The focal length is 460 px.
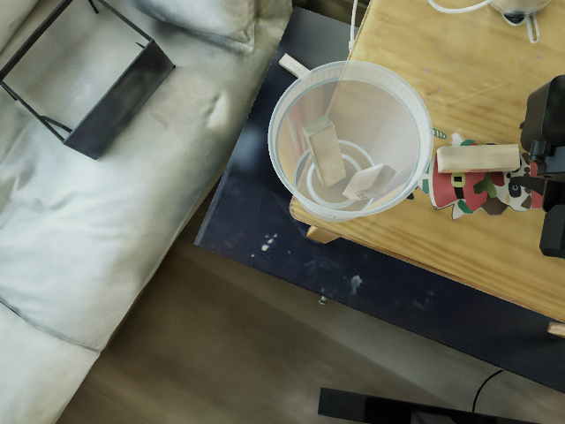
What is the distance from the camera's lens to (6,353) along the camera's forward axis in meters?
1.06

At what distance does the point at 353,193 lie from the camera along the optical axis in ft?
1.39

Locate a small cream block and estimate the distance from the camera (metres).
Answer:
(290,64), 1.041 metres

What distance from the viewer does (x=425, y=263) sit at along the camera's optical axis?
446 mm

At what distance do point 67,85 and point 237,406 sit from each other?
98.9 cm

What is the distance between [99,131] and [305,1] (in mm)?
716

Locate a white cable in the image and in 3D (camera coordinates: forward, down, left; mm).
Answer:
(436,6), at (429, -193, -145)

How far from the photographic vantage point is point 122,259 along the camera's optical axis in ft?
3.48

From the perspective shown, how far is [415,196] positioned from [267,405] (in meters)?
1.06

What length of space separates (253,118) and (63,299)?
0.61m

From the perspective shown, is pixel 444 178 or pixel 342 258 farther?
pixel 342 258

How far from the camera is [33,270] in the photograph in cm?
106.2

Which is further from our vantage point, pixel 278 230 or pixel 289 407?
pixel 289 407

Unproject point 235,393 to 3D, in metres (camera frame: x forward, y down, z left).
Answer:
(1.334, 0.530, 0.138)

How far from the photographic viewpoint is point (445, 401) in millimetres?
1309

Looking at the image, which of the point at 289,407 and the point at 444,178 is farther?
the point at 289,407

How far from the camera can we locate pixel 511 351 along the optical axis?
37.09 inches

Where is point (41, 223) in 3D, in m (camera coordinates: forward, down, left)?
(1.083, 0.028, 0.573)

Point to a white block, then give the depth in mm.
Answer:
[376,188], 379 mm

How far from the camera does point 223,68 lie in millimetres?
1108
